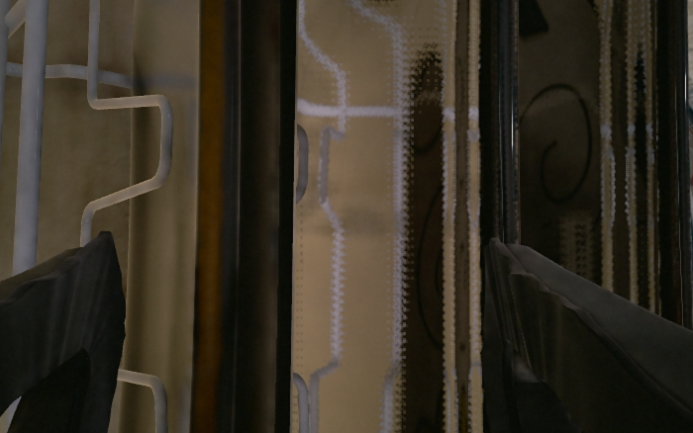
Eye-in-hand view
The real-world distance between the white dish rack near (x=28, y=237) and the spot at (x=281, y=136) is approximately 0.07 m.
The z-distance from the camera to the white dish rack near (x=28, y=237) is 0.17 m.
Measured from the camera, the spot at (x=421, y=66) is 0.18 m away.
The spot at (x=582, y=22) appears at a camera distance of 0.20 m.
